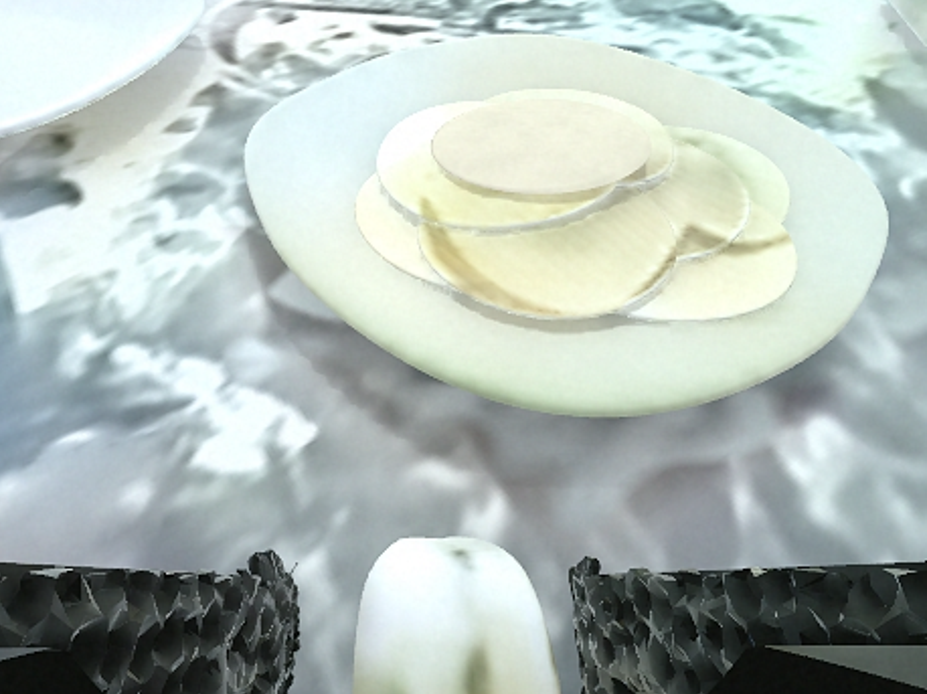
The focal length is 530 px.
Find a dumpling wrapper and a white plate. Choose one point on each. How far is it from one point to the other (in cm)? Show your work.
Dumpling wrapper: pixel (547, 150), depth ~ 17.3 cm
White plate: pixel (525, 357), depth ~ 12.6 cm
Difference in the image plane ~ 6.8 cm
Depth difference = 17.3 - 12.6 = 4.7 cm
Straight-line distance = sqrt(difference in the image plane**2 + depth difference**2) = sqrt(6.8**2 + 4.7**2) = 8.3 cm
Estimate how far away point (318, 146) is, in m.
0.19
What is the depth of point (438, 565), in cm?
8.6
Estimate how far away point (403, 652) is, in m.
0.07
